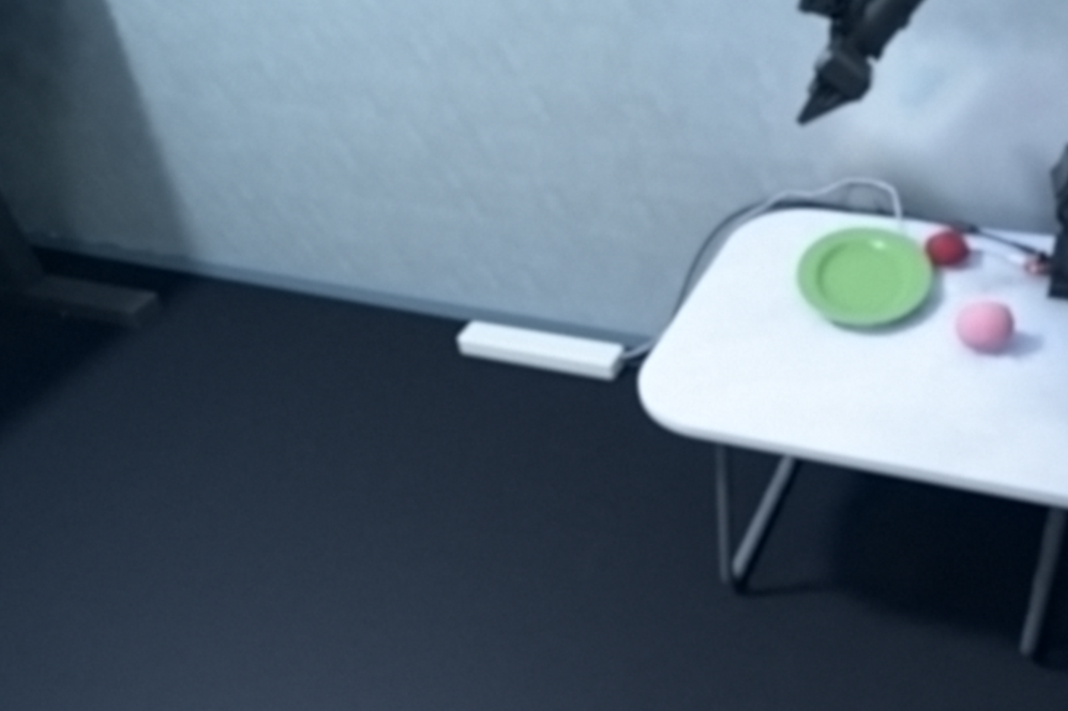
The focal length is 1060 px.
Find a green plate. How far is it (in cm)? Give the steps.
Location: (868, 269)
Opposite edges: (794, 275), (931, 275)
Apparent span = 931 - 794 = 137 px
Real span ~ 16.9 cm
Distance = focal length * real span / apparent span = 1060 * 16.9 / 137 = 130.8 cm
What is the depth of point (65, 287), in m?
2.148
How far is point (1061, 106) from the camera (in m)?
1.332
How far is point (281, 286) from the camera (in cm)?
213.7
